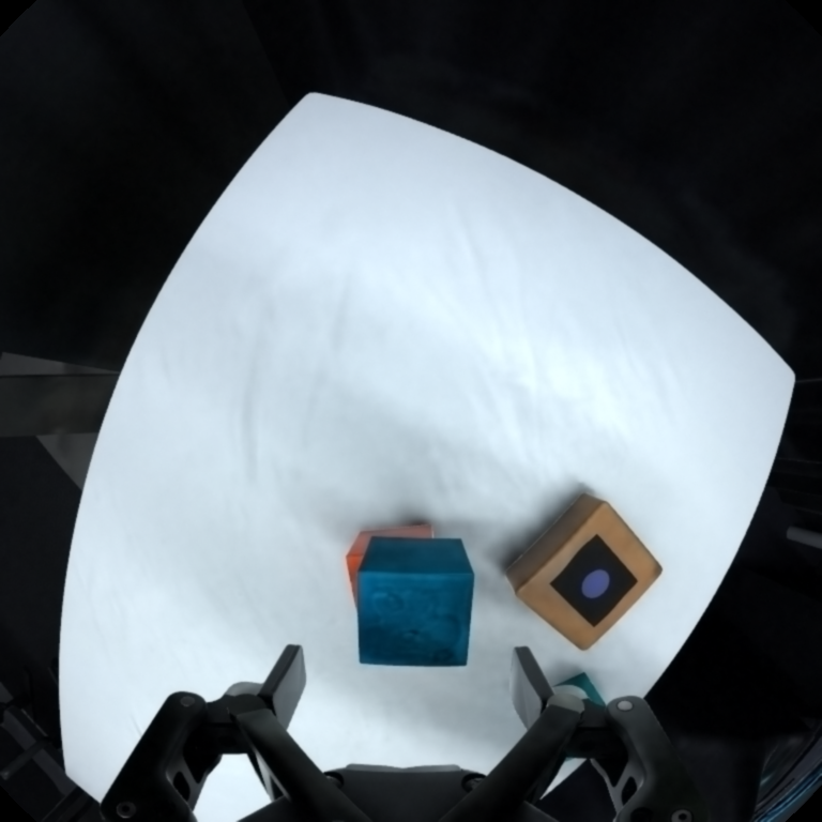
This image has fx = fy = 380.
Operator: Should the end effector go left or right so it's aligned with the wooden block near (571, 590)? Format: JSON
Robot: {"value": "right"}
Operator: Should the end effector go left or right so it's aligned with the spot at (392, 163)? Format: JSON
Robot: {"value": "left"}
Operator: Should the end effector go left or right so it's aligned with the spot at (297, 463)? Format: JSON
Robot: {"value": "left"}
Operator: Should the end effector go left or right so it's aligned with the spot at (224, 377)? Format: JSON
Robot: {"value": "left"}
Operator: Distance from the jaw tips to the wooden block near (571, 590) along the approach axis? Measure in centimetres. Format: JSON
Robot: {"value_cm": 8.5}
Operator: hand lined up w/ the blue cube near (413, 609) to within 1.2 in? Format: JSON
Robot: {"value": true}
